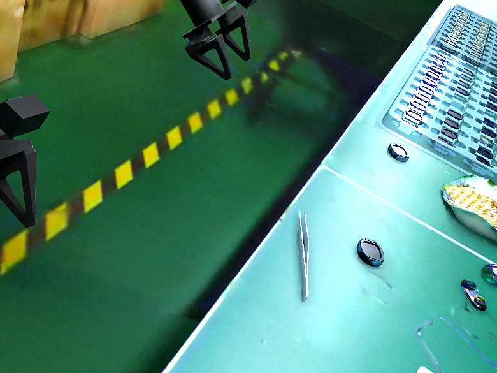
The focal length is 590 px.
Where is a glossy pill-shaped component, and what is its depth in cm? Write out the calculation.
Position in the image: (473, 291)
Edges: (464, 279), (483, 310)
Size in pixels = sqrt((483 - 464)**2 + (310 - 279)**2) = 36 px
Actual size ~ 3.5 cm
Distance from the camera = focal length * actual size / size in pixels = 590 * 3.5 / 36 = 57.4 cm
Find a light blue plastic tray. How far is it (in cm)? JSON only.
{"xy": [397, 124], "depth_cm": 76.5}
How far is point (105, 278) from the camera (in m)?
1.525
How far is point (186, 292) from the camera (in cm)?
158.1
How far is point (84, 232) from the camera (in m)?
1.629
